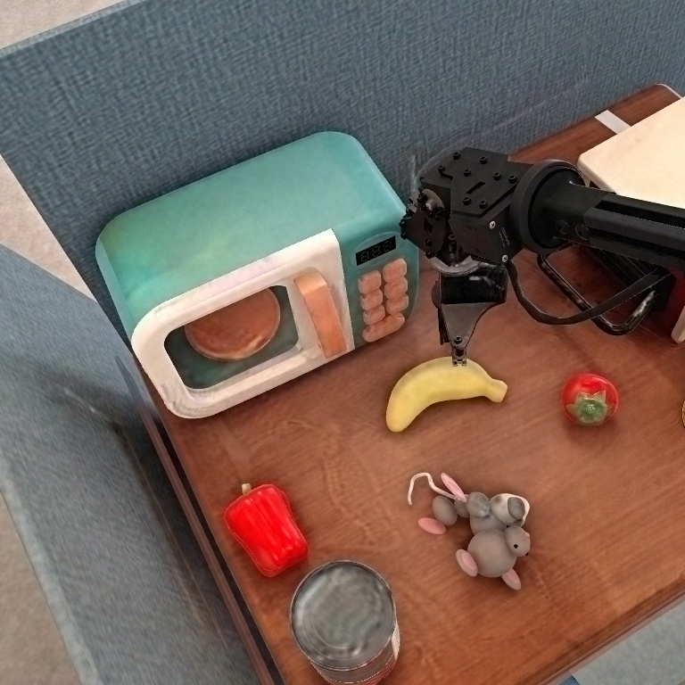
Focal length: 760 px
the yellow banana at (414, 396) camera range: 582 mm
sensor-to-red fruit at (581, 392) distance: 556 mm
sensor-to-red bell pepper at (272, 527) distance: 525 mm
